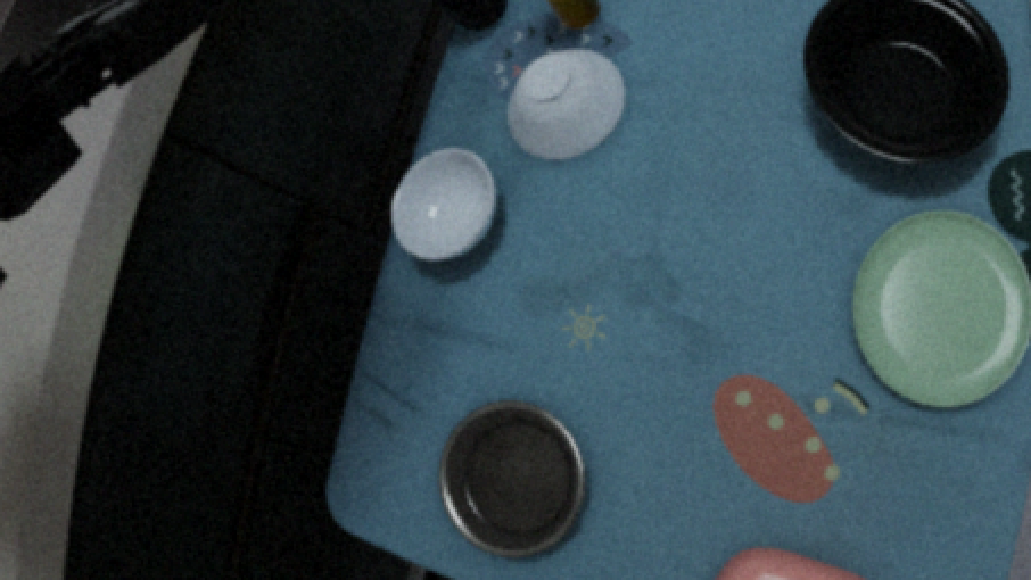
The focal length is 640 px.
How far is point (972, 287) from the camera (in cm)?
36.8
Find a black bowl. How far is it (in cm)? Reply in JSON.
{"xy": [895, 55], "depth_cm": 43.6}
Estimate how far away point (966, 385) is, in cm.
35.1
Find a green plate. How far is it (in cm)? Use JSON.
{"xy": [950, 296], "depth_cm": 37.4}
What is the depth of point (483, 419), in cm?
48.5
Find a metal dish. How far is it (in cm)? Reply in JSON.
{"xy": [483, 492], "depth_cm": 48.0}
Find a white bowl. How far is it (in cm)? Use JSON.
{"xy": [447, 221], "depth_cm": 56.3}
